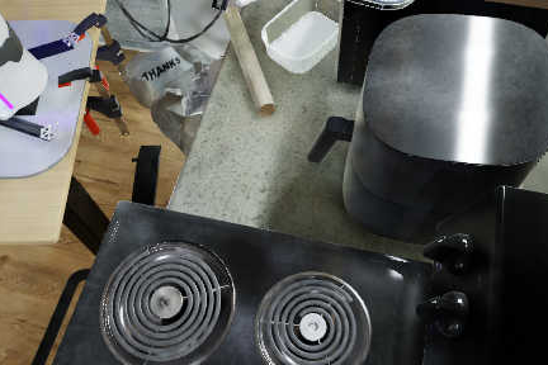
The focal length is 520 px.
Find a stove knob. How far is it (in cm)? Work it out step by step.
Pixel: (450, 250)
Endpoints: (436, 239), (469, 261)
Size in the image = √((469 - 436)² + (261 - 239)²) = 40 px
True size ≈ 4.3 cm
Depth = focal length × true size / size in the image = 520 × 4.3 / 40 = 55.9 cm
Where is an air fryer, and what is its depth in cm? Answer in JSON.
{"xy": [415, 134], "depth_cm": 67.6}
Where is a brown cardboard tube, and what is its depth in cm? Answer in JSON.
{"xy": [239, 33], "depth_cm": 110.1}
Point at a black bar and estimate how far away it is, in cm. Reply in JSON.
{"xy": [56, 321], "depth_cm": 93.3}
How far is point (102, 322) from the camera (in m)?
0.820
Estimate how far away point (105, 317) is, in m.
0.829
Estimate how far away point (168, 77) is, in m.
1.889
